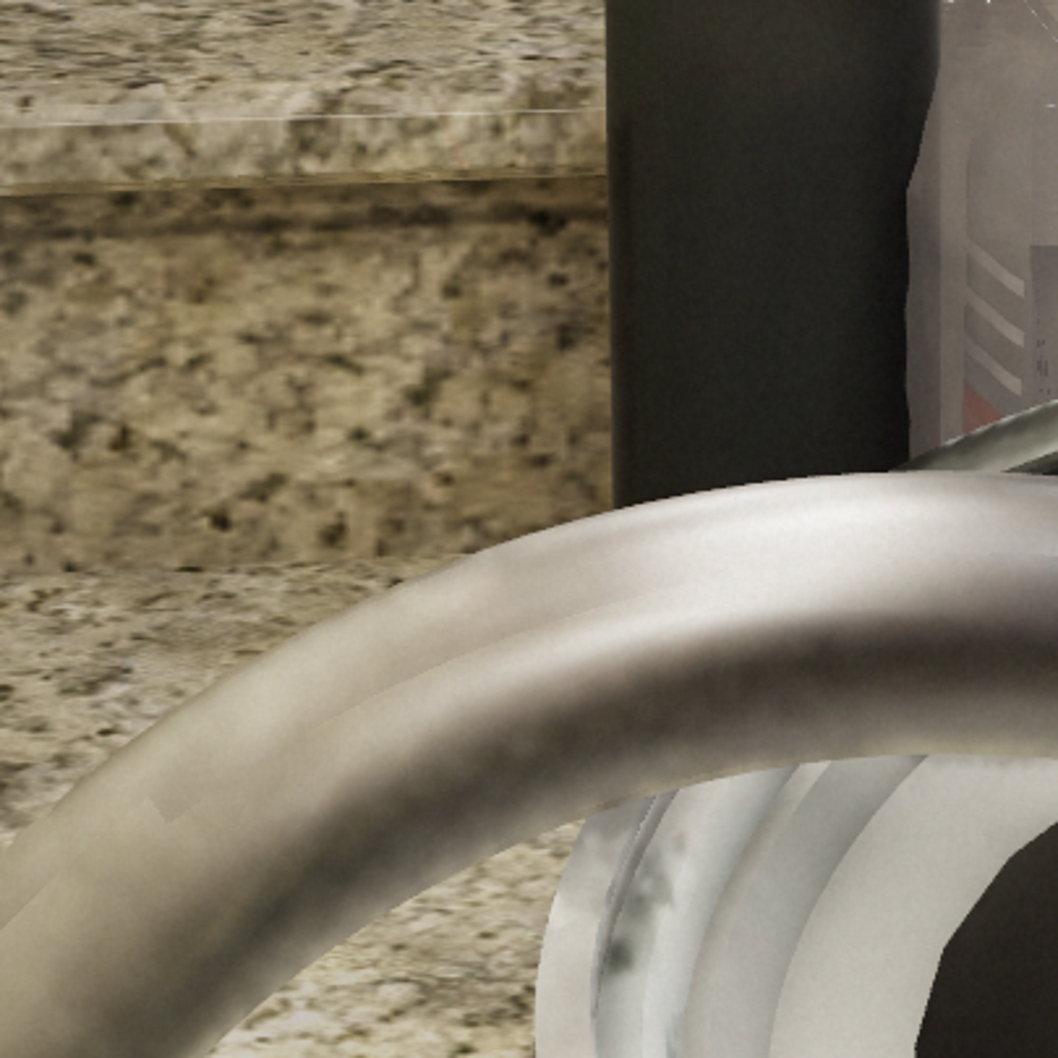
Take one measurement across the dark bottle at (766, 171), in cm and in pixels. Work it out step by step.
True size ≈ 6.5 cm
Endpoints: (606, 174), (914, 170)
Size in pixels = √((914 − 606)² + (174 − 170)²) = 308 px
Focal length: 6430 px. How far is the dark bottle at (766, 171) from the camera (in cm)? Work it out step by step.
Depth = focal length × true size / size in pixels = 6430 × 6.5 / 308 = 135.7 cm
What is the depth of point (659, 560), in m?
0.519
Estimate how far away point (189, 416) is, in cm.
148.2
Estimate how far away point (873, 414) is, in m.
1.359
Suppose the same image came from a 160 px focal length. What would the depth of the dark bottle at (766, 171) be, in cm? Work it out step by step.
Depth = focal length × true size / size in pixels = 160 × 6.5 / 308 = 3.4 cm
